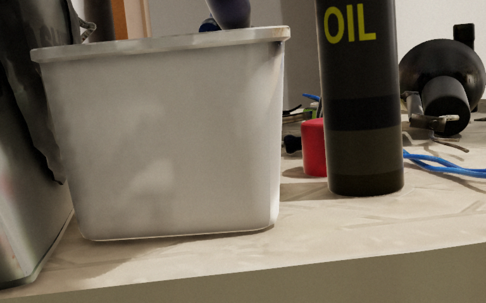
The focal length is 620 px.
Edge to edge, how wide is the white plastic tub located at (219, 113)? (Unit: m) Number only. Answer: 0.126
